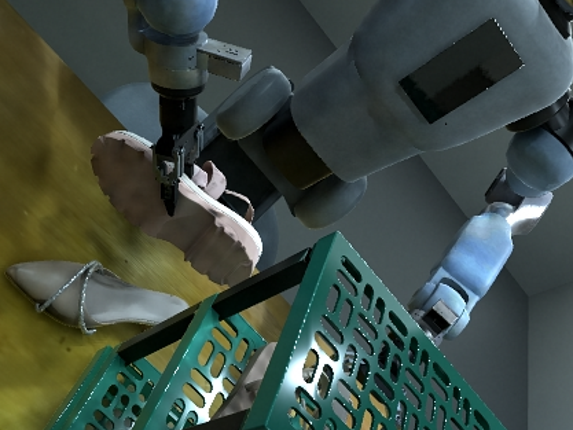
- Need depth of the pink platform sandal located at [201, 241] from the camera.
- 0.93 m.
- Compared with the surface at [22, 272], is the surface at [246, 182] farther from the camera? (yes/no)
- Yes.
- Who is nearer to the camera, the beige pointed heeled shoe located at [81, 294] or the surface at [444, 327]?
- The beige pointed heeled shoe located at [81, 294].
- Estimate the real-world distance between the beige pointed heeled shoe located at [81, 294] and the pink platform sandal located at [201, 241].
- 0.18 m.
